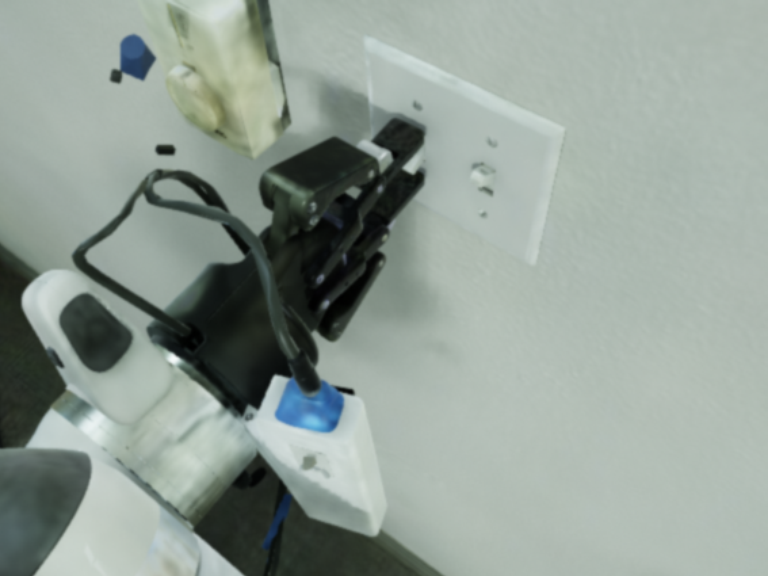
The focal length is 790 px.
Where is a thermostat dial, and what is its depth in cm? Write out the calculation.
Position in the image: (180, 80)
Opposite edges: (169, 73), (221, 125)
Size in pixels = √((221 - 169)² + (125 - 73)²) = 74 px
True size ≈ 4.3 cm
Depth = focal length × true size / size in pixels = 790 × 4.3 / 74 = 45.9 cm
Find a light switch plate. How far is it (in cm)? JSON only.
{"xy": [443, 106], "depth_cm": 40.6}
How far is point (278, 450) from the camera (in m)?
0.318
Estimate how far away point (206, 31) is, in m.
0.430
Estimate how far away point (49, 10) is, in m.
0.649
